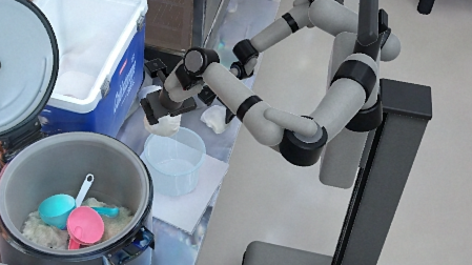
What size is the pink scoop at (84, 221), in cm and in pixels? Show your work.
Physical span ≈ 9.5 cm
Endpoints: (84, 206), (86, 245)
Apparent span = sqrt((86 - 84)^2 + (245 - 206)^2) = 39 px
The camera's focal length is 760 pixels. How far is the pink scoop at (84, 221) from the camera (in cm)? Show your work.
Distance from the camera = focal length * physical span / apparent span = 760 * 9.5 / 39 = 185.1 cm
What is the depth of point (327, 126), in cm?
155.9
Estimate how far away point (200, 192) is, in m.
2.215
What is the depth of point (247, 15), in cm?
286.8
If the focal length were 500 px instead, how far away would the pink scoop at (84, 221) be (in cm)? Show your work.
Distance from the camera = focal length * physical span / apparent span = 500 * 9.5 / 39 = 121.8 cm
